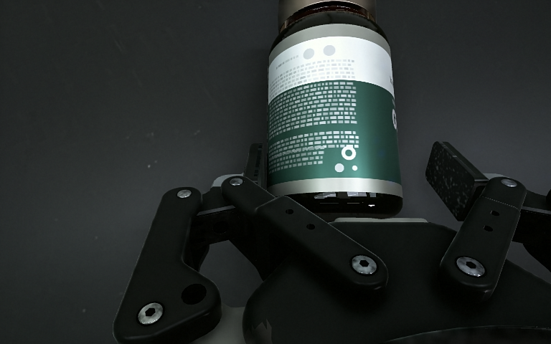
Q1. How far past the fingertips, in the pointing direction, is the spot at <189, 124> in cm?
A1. 2.6

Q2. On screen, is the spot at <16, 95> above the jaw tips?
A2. yes

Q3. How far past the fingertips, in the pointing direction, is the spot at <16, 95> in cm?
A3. 3.9

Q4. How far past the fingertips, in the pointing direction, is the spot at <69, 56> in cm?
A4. 5.9

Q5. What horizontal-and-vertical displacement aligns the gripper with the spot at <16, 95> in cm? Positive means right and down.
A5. [-20.7, -1.6]

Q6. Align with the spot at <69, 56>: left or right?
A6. left

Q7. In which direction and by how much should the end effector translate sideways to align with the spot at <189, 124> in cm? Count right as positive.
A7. -9.2

